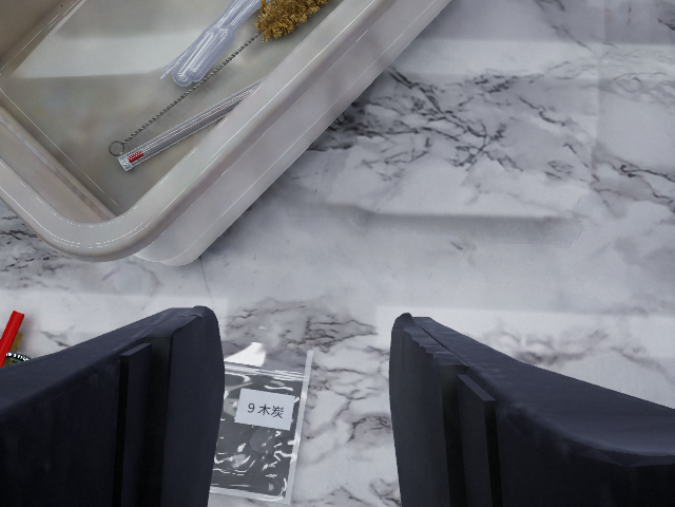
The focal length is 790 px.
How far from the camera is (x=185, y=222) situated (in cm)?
35.7

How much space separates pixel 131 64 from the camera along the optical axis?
46.3 centimetres

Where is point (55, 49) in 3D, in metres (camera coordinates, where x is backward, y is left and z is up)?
(-0.467, 0.167, 0.121)

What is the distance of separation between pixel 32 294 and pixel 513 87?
299 mm

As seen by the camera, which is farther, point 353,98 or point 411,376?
point 353,98

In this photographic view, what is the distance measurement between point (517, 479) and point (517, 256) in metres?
0.396

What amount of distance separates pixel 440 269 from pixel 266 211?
10.3cm

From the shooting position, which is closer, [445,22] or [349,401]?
[349,401]

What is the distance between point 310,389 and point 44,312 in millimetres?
154

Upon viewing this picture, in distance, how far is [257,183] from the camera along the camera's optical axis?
1.370 ft

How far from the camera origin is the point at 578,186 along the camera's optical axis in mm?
445

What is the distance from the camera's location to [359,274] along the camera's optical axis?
0.437 meters

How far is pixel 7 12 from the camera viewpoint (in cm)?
44.2

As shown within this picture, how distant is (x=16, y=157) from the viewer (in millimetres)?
336

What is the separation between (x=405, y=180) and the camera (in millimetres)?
448

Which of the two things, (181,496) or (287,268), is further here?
(287,268)

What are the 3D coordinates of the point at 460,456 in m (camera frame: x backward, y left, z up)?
(-0.066, -0.010, -0.017)
